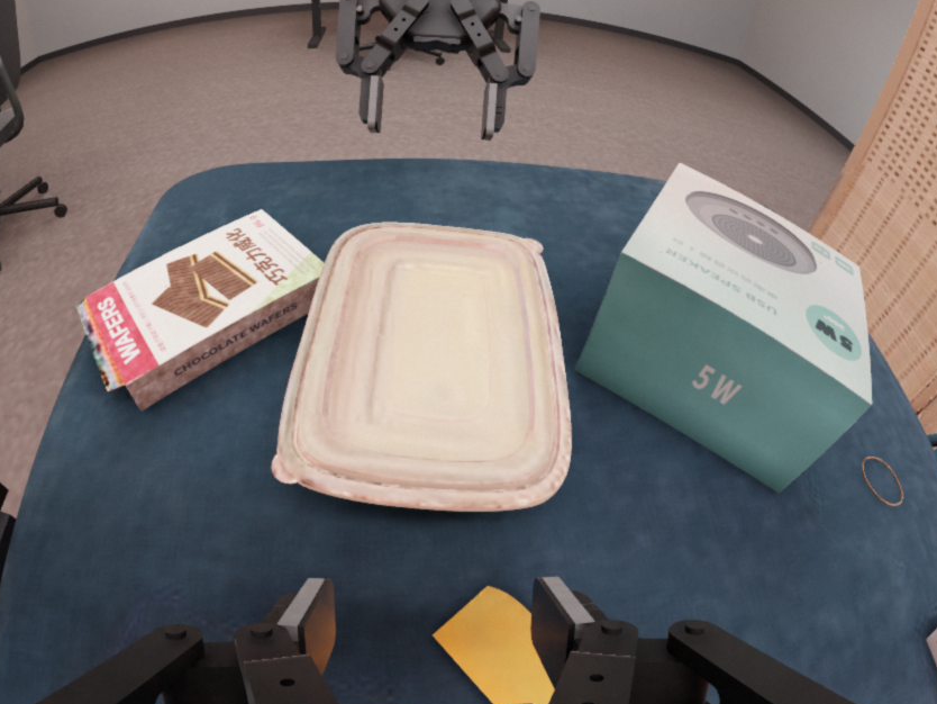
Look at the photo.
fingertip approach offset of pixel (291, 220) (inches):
10.1
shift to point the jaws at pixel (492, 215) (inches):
2.3 to the right and 8.8 up
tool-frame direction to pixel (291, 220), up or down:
up
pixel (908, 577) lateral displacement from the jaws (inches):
13.3 to the right
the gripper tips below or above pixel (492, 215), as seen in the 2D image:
below
